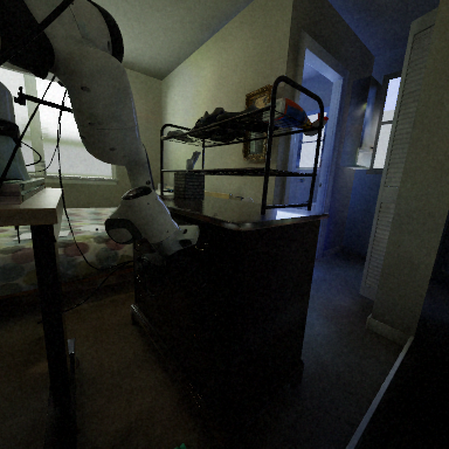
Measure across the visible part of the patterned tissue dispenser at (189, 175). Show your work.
Actual size ≈ 14.5 cm
Edge pixels: (174, 175), (204, 175)
Apparent size = 204 − 174 = 30 px
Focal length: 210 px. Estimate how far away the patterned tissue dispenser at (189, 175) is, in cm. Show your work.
Depth = focal length × actual size / apparent size = 210 × 14.5 / 30 = 101.5 cm
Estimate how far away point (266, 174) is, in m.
0.638
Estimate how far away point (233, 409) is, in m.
0.673
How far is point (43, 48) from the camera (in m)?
0.305
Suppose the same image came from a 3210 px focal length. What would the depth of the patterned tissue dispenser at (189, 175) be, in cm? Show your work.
Depth = focal length × actual size / apparent size = 3210 × 14.5 / 30 = 1551.5 cm
